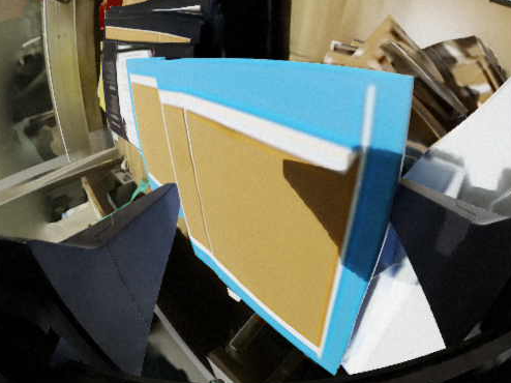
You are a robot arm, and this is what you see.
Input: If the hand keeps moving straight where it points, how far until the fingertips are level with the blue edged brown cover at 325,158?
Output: 0.010 m
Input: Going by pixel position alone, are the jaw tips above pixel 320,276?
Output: yes
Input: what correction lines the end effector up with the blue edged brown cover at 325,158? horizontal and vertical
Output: right by 0.019 m; up by 0.010 m
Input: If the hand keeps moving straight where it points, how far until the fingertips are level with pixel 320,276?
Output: 0.011 m
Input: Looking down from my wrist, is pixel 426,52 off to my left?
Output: no
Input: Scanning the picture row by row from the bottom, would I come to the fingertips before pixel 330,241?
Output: no
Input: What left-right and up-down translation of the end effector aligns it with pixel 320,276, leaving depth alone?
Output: right by 0.024 m; down by 0.066 m
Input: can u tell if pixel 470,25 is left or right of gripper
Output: right
